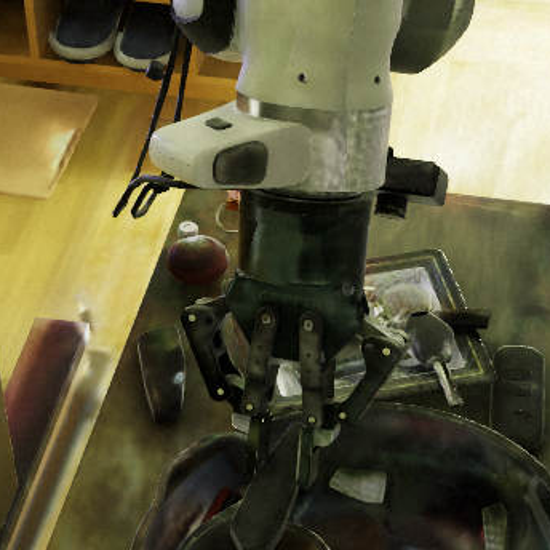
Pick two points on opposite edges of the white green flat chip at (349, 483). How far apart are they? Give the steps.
True size ≈ 3.6 cm
Edges: (329, 481), (384, 488)
Size in pixels = √((384 - 329)² + (488 - 481)²) = 55 px
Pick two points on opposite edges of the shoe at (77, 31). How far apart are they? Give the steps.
True size ≈ 10.8 cm
Edges: (49, 31), (119, 31)
Size in pixels = 119 - 49 = 70 px
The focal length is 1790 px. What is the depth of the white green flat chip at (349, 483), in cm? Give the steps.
Distance from the camera = focal length · true size / size in pixels = 1790 · 3.6 / 55 = 117.2 cm
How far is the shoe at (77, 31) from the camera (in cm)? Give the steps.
Distance from the camera = focal length · true size / size in pixels = 1790 · 10.8 / 70 = 276.2 cm
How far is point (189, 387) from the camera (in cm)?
124.2
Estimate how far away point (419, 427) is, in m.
1.157
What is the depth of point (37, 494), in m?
2.189
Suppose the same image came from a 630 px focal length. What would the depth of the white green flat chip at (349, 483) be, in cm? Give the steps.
Distance from the camera = focal length · true size / size in pixels = 630 · 3.6 / 55 = 41.2 cm
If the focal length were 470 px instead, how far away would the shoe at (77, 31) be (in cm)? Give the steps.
Distance from the camera = focal length · true size / size in pixels = 470 · 10.8 / 70 = 72.5 cm
